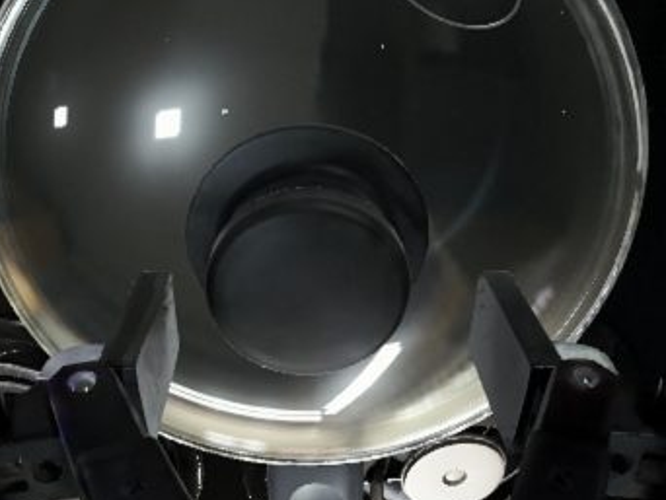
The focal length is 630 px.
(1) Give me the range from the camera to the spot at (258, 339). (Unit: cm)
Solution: 12.7 cm.
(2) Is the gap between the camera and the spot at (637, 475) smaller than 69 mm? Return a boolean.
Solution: False
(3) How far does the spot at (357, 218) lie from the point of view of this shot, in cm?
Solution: 11.7 cm.
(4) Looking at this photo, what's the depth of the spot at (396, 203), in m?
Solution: 0.140 m.
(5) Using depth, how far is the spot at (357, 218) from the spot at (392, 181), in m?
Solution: 0.024 m.
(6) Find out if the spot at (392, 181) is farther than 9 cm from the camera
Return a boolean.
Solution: True
